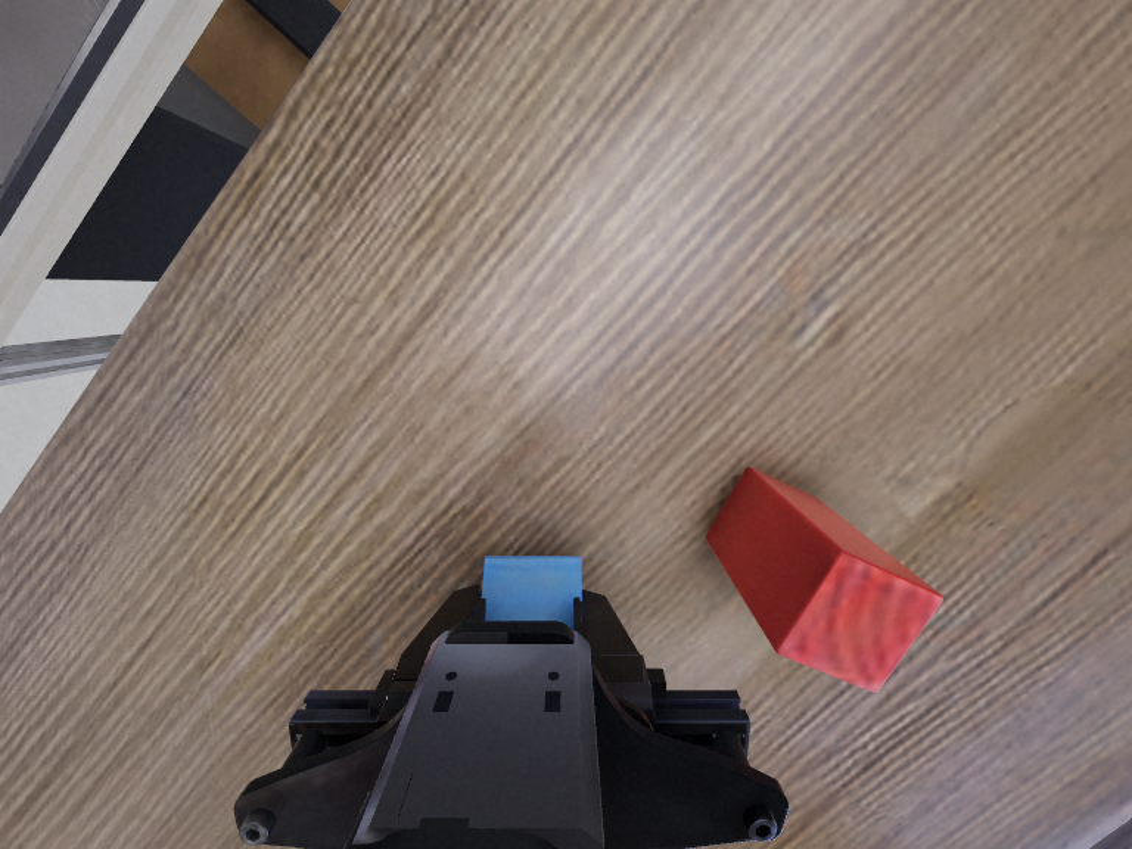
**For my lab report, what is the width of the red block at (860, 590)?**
around 61 millimeters

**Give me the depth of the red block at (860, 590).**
around 117 millimeters

